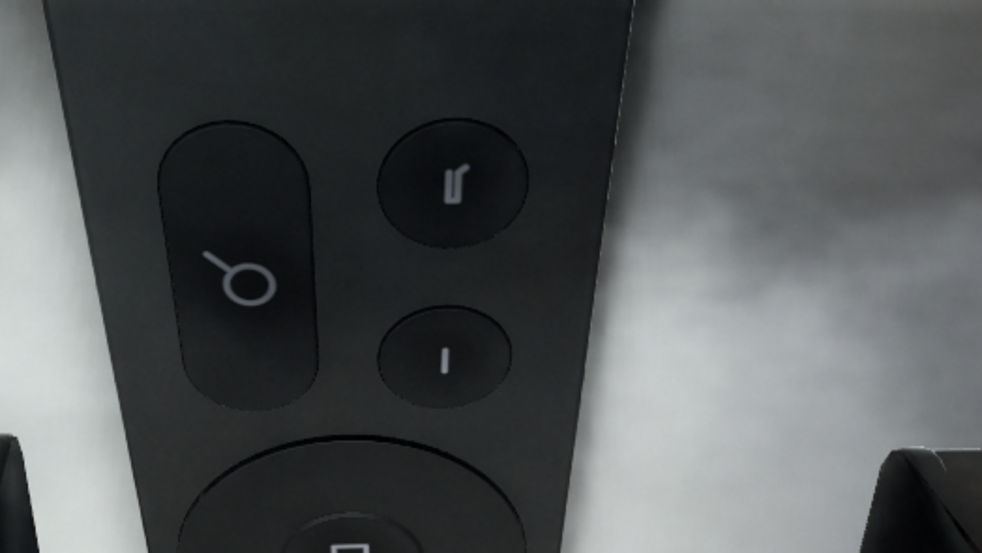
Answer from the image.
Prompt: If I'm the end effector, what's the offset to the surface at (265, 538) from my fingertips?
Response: Left by 0.7 inches, down by 1.1 inches and forward by 1.5 inches

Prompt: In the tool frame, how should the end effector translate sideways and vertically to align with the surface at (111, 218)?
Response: Left by 1.1 inches and up by 0.5 inches

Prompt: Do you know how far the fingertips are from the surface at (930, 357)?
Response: 2.7 inches

